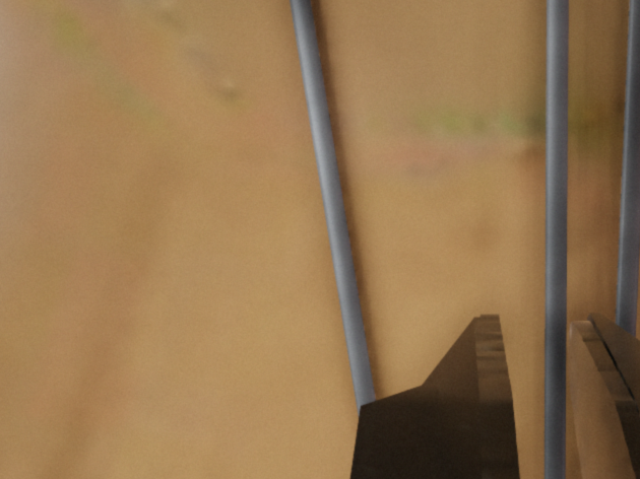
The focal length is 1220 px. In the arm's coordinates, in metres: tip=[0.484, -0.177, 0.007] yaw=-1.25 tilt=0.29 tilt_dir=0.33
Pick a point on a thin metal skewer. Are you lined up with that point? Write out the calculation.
Thin metal skewer: pixel (553, 164)
Where the gripper would land: (525, 318)
Error right in the picture ~ 0.002 m
Error up in the picture ~ 0.019 m
Picture right, in the arm's axes = (cos(yaw), sin(yaw)) = (cos(-1.25), sin(-1.25)) = (0.315, -0.949)
Picture up, in the arm's axes = (-sin(yaw), cos(yaw)) = (0.949, 0.315)
Move = error right * picture right + error up * picture up = 0.002 * (0.315, -0.949) + 0.019 * (0.949, 0.315) = (0.019, 0.004) m
New position = tip + move = (0.484, -0.177) + (0.019, 0.004) = (0.503, -0.173) m
Distance to move = sqrt(0.019**2 + 0.004**2) = 0.019 m
Lined up (within 0.02 m)? 0.019 < 0.02, so yes
